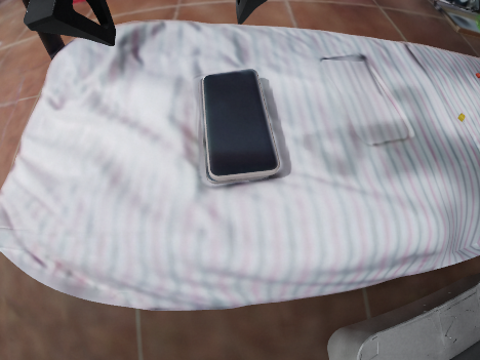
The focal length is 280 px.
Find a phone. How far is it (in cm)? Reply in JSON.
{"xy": [229, 146], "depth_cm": 29.4}
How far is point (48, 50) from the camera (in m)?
0.365
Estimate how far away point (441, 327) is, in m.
0.371
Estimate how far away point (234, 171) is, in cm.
27.8
